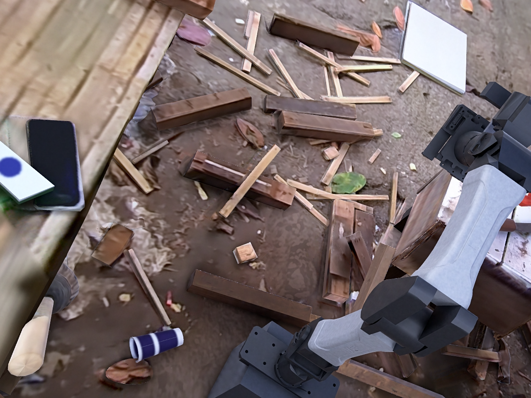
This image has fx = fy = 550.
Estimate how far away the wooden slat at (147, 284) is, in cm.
126.8
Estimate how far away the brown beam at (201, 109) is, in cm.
143.0
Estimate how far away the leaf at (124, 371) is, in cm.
112.3
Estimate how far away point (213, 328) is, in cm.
128.2
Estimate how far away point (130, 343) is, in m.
1.184
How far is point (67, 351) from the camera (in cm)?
113.4
